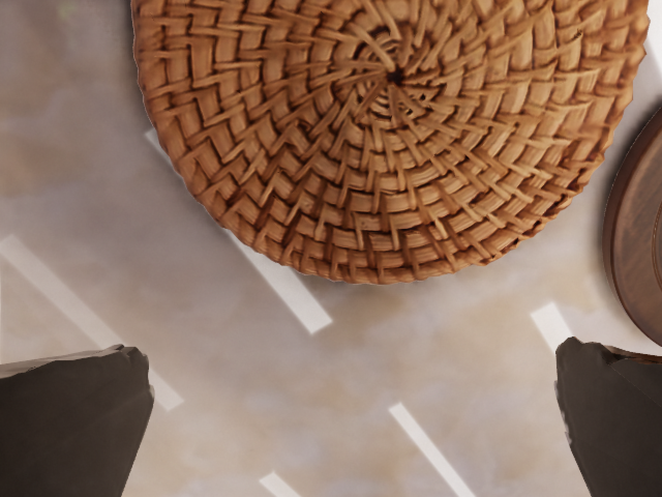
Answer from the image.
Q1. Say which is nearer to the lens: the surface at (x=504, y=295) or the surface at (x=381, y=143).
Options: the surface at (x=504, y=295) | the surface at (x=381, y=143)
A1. the surface at (x=381, y=143)

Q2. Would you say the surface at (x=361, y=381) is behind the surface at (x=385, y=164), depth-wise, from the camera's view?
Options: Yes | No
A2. Yes

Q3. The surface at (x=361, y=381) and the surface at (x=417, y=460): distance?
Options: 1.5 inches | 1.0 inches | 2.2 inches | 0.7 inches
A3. 1.5 inches

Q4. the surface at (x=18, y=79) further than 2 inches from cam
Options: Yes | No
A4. Yes

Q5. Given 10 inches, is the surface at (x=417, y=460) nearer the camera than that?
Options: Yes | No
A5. Yes

